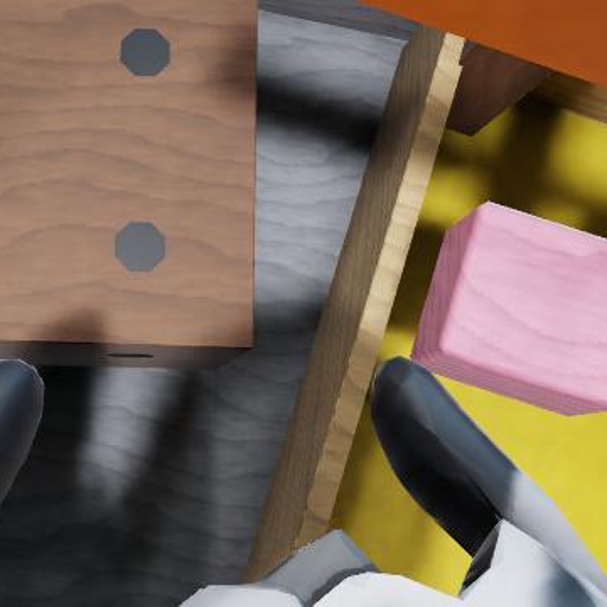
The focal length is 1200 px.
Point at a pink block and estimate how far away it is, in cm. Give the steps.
Location: (491, 322)
Edge pixels: (509, 397), (563, 226)
Size in pixels = √((563 − 509)² + (397 − 226)²) = 179 px
Actual size ≈ 2.7 cm
Distance = focal length × actual size / size in pixels = 1200 × 2.7 / 179 = 18.1 cm
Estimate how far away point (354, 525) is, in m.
0.263
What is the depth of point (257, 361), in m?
0.276
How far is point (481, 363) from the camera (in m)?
0.171
